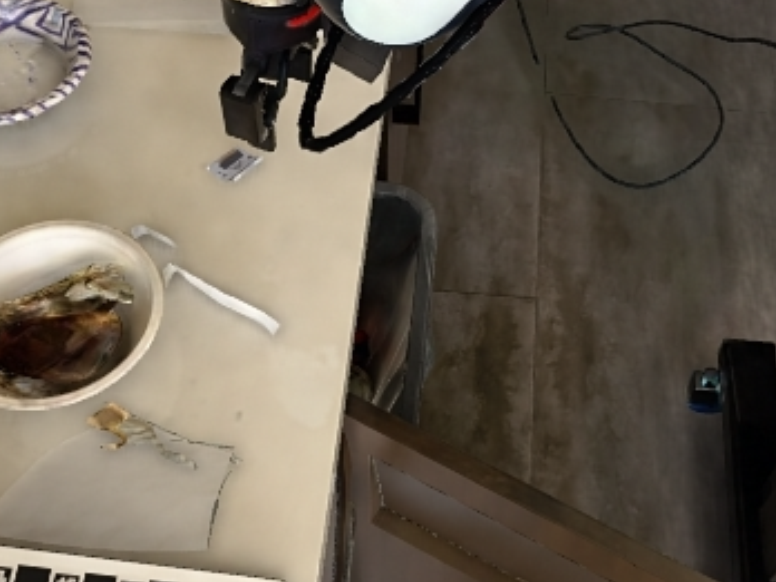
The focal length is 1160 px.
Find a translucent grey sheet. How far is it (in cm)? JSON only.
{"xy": [134, 480], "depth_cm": 81.4}
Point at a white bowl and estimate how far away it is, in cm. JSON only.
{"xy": [47, 246], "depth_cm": 87.7}
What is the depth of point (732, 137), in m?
2.219
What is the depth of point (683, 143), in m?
2.195
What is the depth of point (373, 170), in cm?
101.3
